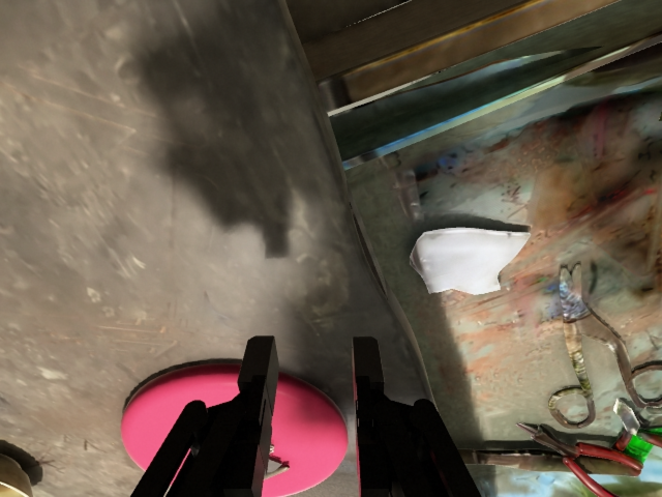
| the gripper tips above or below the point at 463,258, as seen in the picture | below |
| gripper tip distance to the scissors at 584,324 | 26.4 cm |
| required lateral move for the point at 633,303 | right |
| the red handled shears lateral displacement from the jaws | 27.8 cm right |
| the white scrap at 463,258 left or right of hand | right |
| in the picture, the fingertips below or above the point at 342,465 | above |
